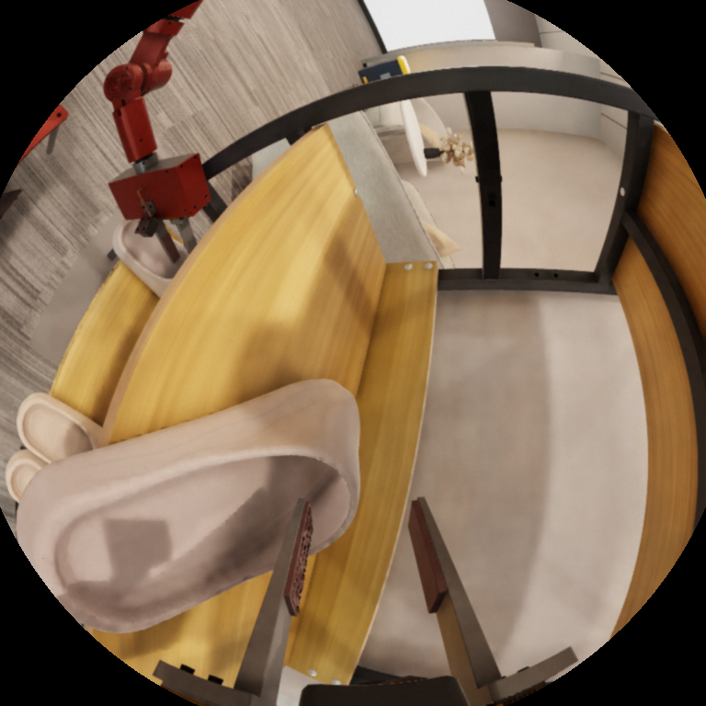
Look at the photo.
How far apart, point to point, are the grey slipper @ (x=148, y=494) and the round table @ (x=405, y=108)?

Best guess: 166.7cm.

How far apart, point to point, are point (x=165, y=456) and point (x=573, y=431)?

Best guess: 37.6cm.

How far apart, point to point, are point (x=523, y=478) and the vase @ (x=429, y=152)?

Best guess: 186.8cm.

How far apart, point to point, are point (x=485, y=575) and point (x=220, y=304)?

Best guess: 35.6cm.

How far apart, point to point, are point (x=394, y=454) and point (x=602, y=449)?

Best guess: 26.5cm.

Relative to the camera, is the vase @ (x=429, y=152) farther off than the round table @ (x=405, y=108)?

yes

